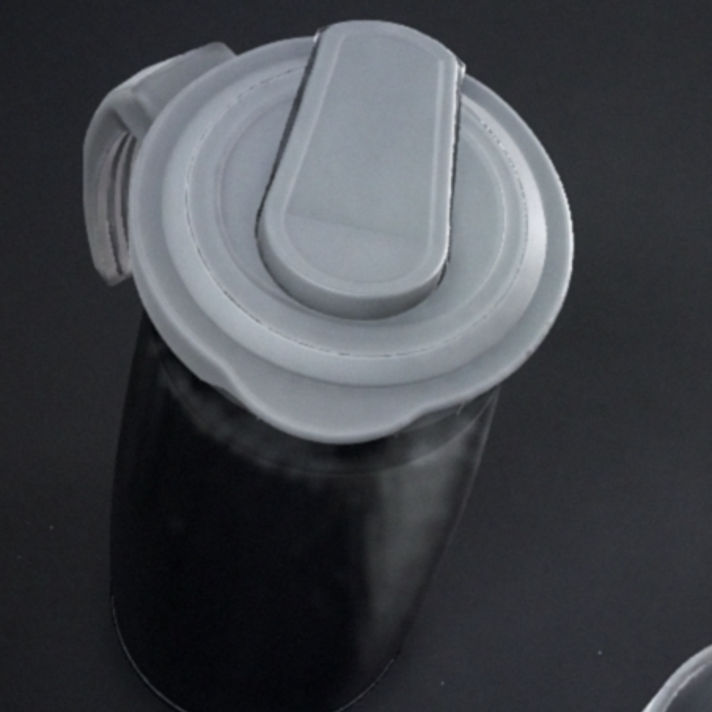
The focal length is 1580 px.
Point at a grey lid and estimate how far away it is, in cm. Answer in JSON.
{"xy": [272, 241], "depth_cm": 29.3}
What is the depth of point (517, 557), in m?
0.54
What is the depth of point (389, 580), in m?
0.39
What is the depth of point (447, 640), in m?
0.52
